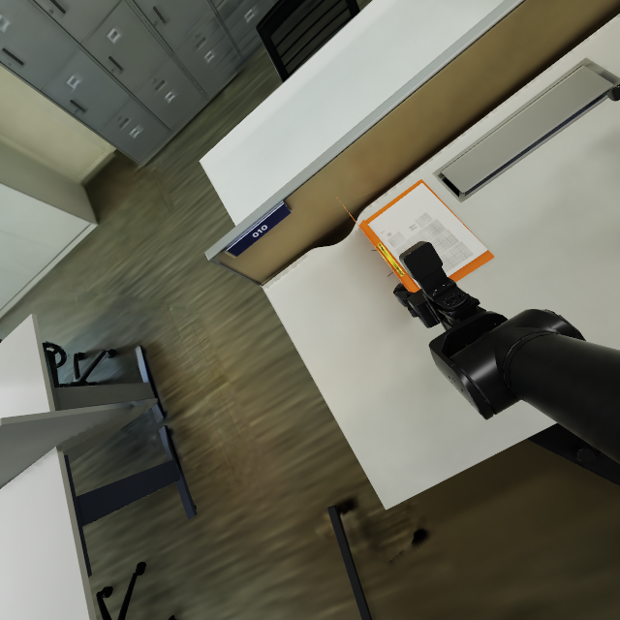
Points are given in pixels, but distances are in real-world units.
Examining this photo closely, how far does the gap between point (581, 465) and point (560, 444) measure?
8.9cm

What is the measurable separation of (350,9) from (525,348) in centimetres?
170.7

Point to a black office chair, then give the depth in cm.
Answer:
[288, 48], 129.8 cm

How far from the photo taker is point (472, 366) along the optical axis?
1.027 ft

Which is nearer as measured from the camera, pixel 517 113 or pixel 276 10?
pixel 517 113

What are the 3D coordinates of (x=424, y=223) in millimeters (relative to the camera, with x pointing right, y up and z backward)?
(358, 270, -888)

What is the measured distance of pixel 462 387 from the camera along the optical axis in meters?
0.316

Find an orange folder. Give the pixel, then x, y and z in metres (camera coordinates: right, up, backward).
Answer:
(411, 285), at (0.308, 0.075, -0.867)

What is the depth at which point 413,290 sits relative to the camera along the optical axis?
864 millimetres

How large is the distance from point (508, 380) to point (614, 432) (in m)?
0.111

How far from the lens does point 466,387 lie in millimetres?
307

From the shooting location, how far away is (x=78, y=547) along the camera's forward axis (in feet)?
4.254

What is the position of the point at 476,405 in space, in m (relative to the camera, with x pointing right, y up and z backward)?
(0.177, -0.102, -0.303)

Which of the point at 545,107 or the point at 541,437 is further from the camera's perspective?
the point at 541,437

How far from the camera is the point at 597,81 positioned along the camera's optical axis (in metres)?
0.792

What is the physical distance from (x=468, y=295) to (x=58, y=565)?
2.031 meters

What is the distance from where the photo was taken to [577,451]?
103.9cm

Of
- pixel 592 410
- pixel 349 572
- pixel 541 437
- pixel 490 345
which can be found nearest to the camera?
pixel 592 410

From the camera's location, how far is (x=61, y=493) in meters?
1.379
